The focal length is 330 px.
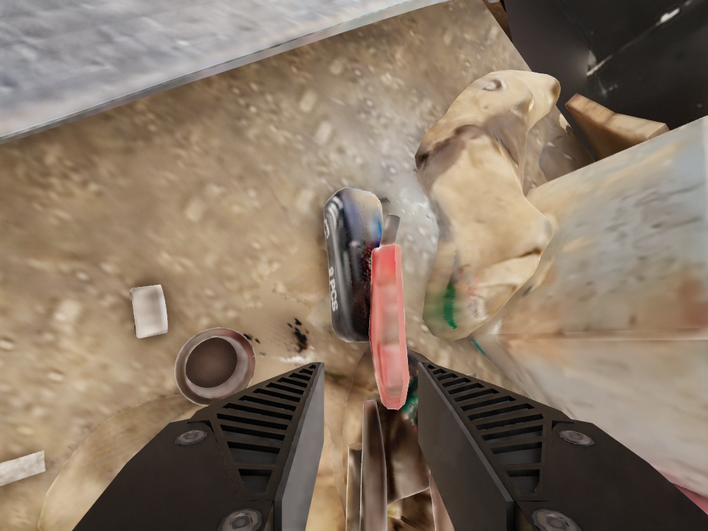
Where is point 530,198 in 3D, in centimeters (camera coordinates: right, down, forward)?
(19.6, -7.5, 36.3)

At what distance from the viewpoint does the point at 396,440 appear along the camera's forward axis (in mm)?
201

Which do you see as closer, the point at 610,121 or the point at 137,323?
the point at 137,323

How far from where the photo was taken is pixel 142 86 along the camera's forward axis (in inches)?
5.98

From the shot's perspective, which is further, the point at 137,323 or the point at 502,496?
the point at 137,323

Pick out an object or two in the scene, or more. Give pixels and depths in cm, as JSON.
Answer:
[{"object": "crumpled beige cloth", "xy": [476, 269], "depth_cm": 26.4}, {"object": "socket", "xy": [210, 366], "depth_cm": 18.0}]

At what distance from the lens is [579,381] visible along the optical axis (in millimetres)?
246

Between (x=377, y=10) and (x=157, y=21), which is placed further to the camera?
(x=377, y=10)

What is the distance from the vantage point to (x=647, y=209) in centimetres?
23.6

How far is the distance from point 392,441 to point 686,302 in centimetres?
18.2

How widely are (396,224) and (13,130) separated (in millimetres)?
173

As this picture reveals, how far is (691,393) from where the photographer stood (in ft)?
0.641

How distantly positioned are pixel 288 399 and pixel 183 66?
16.9cm

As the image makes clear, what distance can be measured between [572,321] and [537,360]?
0.163 feet

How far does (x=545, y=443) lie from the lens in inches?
2.45

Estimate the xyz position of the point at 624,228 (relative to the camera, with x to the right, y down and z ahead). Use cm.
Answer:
(19.9, -2.7, 24.0)

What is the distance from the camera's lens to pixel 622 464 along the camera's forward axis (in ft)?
0.183

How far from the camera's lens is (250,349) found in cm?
16.2
